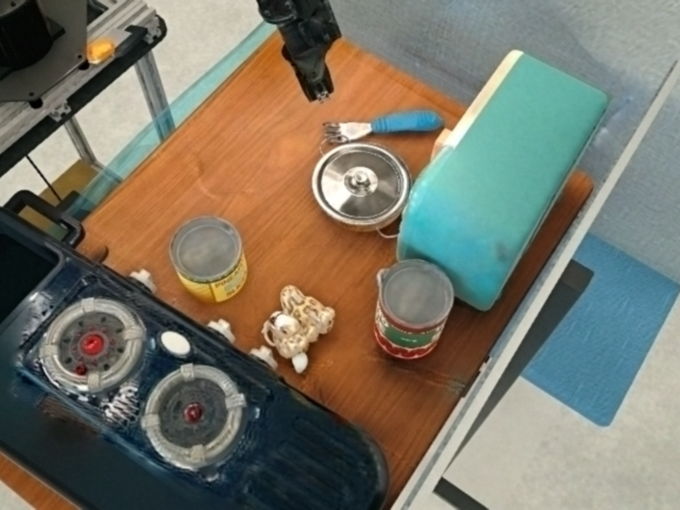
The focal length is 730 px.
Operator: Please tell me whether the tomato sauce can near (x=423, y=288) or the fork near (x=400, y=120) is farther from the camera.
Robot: the fork
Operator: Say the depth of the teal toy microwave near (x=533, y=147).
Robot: 0.621 metres
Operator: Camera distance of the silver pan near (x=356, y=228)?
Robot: 0.743 metres
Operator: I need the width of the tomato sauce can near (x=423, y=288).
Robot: 0.064 metres
